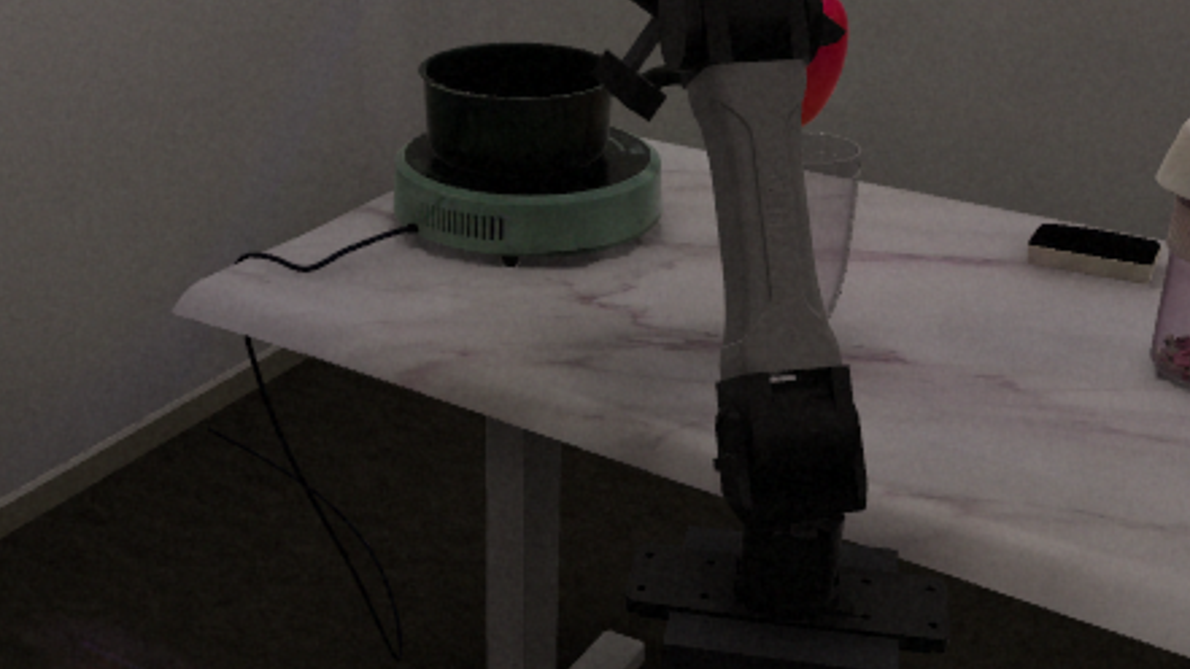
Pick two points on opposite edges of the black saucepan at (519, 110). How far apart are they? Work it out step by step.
Real size ≈ 17.9 cm
Endpoints: (427, 110), (609, 110)
Apparent size = 609 − 427 = 182 px
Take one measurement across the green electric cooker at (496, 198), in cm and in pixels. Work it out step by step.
Real size ≈ 26.5 cm
Endpoints: (394, 201), (660, 194)
Apparent size = √((660 − 394)² + (201 − 194)²) = 266 px
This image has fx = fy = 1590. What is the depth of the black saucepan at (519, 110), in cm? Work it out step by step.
Distance = focal length × real size ÷ apparent size = 1590 × 17.9 ÷ 182 = 156.4 cm
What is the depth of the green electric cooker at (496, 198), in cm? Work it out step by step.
Distance = focal length × real size ÷ apparent size = 1590 × 26.5 ÷ 266 = 158.4 cm
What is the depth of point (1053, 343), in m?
1.36
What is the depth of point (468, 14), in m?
2.79
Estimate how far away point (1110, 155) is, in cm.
226.9
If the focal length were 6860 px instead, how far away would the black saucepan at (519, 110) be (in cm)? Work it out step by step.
Distance = focal length × real size ÷ apparent size = 6860 × 17.9 ÷ 182 = 674.7 cm
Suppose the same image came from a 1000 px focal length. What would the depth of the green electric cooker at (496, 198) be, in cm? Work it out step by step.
Distance = focal length × real size ÷ apparent size = 1000 × 26.5 ÷ 266 = 99.6 cm
